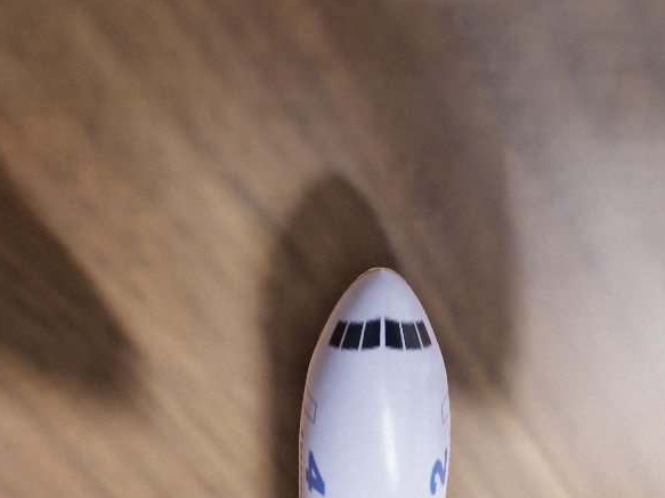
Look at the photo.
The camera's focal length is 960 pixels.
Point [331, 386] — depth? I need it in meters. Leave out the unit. 0.097
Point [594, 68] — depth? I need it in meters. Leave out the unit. 0.103
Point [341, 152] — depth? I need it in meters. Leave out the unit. 0.106
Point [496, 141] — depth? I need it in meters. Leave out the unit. 0.106
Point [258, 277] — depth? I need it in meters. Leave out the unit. 0.113
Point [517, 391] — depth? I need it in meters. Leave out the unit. 0.122
